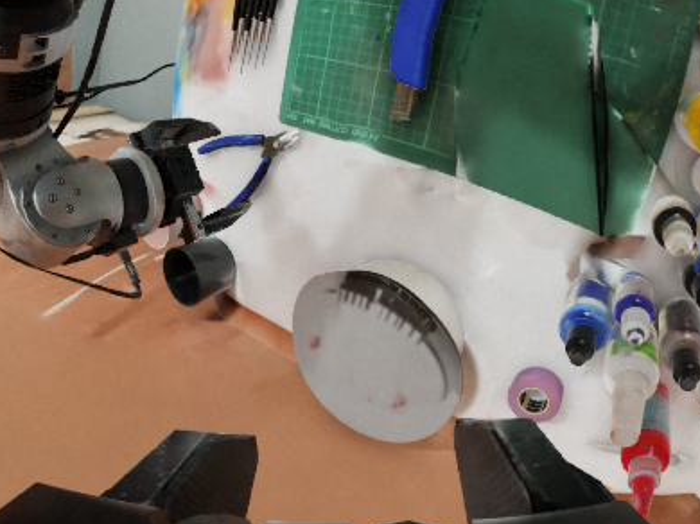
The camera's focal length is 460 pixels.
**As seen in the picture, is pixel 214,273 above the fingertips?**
yep

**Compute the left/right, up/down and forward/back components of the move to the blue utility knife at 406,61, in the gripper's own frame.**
right: 3.0 cm, up: 17.3 cm and forward: 20.9 cm

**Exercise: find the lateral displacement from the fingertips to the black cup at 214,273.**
left: 15.7 cm

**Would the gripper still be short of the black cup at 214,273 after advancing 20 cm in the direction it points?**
yep

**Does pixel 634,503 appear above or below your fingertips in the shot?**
below

